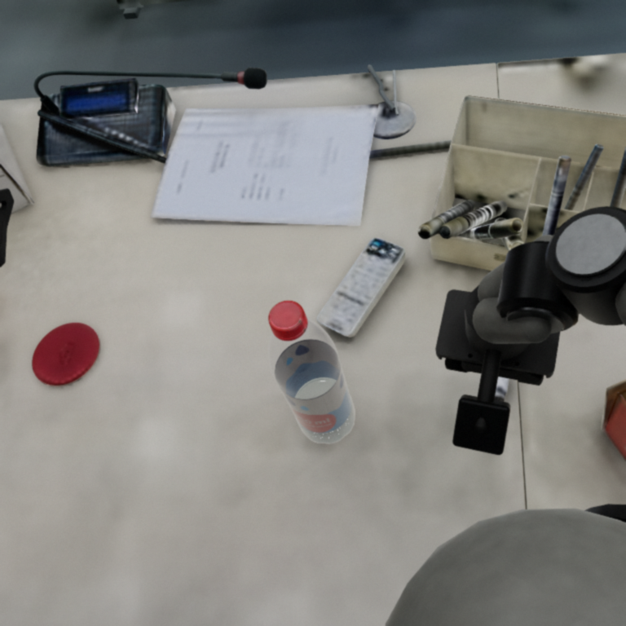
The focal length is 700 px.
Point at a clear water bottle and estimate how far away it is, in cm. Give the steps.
Pixel: (323, 382)
Edge pixels: (284, 397), (342, 369)
Apparent size = √((342 − 284)² + (397 − 369)²) = 64 px
True size ≈ 6.2 cm
Distance from the camera = focal length × true size / apparent size = 700 × 6.2 / 64 = 67.8 cm
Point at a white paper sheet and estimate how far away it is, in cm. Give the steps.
Pixel: (308, 175)
Edge pixels: (166, 159), (368, 165)
Apparent size = √((368 − 166)² + (165 − 159)²) = 202 px
True size ≈ 29.5 cm
Distance from the camera = focal length × true size / apparent size = 700 × 29.5 / 202 = 102.2 cm
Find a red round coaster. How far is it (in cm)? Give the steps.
Pixel: (56, 350)
Edge pixels: (40, 381), (92, 328)
Apparent size = √((92 − 40)² + (381 − 328)²) = 74 px
True size ≈ 9.1 cm
Distance from the camera = focal length × true size / apparent size = 700 × 9.1 / 74 = 86.1 cm
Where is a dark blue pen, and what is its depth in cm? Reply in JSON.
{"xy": [556, 195], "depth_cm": 75.6}
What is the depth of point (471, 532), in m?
0.16
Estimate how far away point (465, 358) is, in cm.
61.5
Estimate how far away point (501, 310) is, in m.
0.52
